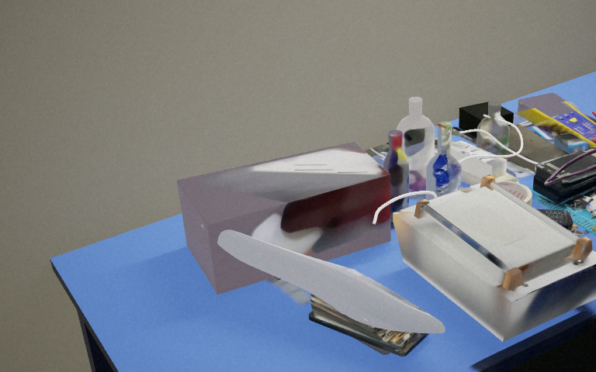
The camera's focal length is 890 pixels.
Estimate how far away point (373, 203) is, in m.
1.453
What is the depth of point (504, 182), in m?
1.580
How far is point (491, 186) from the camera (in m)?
1.419
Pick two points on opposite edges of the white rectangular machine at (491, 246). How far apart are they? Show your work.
Actual span ~ 27.6 cm
Edge pixels: (433, 199), (571, 310)
Apparent span = sqrt((571 - 433)**2 + (310 - 199)**2) = 177 px
